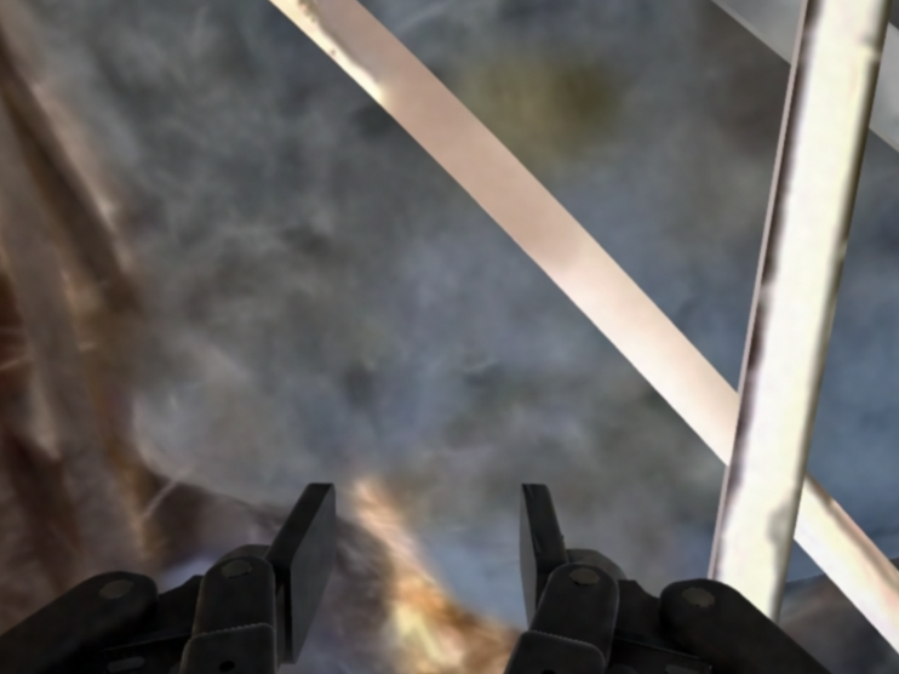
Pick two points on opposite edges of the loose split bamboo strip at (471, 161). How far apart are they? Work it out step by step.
Real size ≈ 2.2 cm
Opposite edges: (454, 179), (496, 137)
Size in the image = √((496 − 454)² + (179 − 137)²) = 59 px
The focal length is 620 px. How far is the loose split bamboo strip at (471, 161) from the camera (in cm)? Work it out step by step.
Depth = focal length × real size ÷ size in the image = 620 × 2.2 ÷ 59 = 23.1 cm
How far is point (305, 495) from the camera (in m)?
0.146
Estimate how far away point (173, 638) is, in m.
0.103
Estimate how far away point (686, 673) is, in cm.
9.9
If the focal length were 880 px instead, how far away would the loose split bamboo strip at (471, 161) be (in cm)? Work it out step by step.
Depth = focal length × real size ÷ size in the image = 880 × 2.2 ÷ 59 = 32.8 cm
